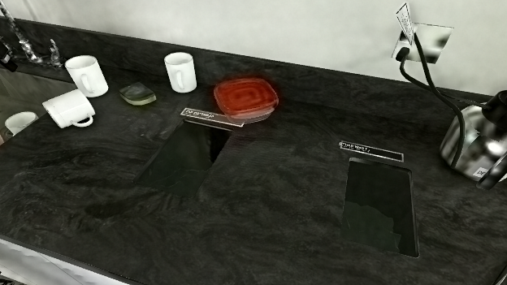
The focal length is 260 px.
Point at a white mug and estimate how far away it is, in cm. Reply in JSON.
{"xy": [66, 114], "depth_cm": 64.3}
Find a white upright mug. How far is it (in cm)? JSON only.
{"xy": [96, 81], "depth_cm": 74.2}
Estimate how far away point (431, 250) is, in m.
0.479
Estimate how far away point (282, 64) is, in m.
0.715
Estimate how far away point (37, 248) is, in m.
0.475
